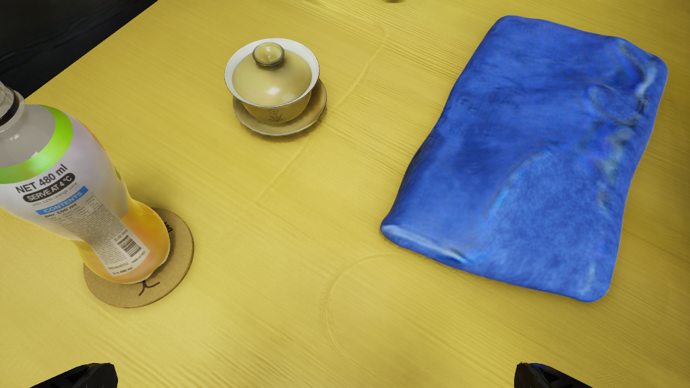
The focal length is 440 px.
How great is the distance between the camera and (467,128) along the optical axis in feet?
1.466

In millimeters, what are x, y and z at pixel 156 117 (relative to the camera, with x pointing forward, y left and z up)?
(479, 203, 82)

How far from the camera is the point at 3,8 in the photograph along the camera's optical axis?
495mm

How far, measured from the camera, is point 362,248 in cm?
40.4

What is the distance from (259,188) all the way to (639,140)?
14.66 inches

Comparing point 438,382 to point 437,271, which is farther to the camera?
point 437,271

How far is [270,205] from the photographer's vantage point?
1.398ft

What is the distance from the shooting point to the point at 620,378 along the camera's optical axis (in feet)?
1.149

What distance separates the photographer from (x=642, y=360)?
35.7cm

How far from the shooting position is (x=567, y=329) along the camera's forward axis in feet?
1.212

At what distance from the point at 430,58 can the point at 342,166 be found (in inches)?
7.31

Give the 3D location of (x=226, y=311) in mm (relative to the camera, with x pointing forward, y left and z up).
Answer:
(375, 100, -99)

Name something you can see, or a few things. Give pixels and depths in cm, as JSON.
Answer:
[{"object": "blue towel", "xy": [545, 172], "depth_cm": 39.6}, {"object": "teacup lid", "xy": [259, 71], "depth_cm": 41.8}, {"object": "teacup bowl", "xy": [274, 117], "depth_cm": 43.5}, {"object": "water bottle", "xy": [64, 154], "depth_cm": 24.8}]

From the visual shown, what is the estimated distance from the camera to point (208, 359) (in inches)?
14.02

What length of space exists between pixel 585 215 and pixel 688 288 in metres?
0.108

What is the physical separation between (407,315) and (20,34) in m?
0.547

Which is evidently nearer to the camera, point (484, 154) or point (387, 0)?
point (484, 154)

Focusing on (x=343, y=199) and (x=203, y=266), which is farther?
(x=343, y=199)
